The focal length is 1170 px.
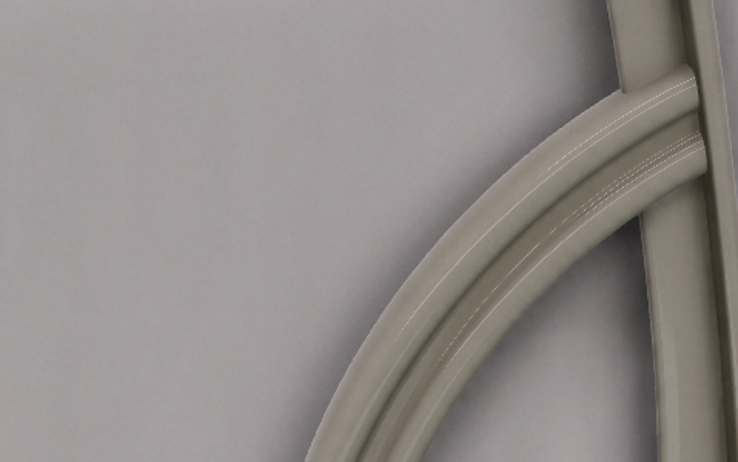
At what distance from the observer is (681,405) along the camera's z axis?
0.113 metres

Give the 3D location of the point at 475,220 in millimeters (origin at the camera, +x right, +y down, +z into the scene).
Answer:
(9, -1, 105)

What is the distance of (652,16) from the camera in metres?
0.101

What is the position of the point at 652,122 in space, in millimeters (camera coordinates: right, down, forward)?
(25, -9, 102)

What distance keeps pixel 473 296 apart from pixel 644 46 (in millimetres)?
27

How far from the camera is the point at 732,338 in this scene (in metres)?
0.108

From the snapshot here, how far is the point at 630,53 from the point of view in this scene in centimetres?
10.2

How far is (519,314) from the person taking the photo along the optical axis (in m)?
0.107

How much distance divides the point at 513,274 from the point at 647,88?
20mm

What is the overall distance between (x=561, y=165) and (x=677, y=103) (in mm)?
11

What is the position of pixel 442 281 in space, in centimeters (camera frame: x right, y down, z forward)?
(0.7, 0.4, 10.4)

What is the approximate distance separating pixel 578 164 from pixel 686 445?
0.032 meters

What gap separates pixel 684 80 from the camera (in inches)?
4.00

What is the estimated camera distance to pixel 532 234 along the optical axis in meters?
0.105

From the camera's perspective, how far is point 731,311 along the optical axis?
0.351ft

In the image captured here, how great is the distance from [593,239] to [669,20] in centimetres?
2.0

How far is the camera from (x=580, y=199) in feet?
0.343
